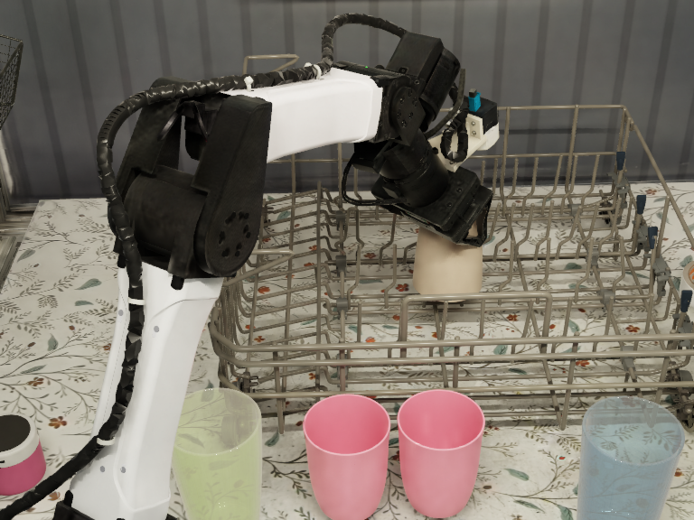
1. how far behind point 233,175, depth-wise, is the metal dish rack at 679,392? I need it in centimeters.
34.6 cm.
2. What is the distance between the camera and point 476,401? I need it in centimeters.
109.3 cm.
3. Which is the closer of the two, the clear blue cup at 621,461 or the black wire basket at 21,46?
The clear blue cup.
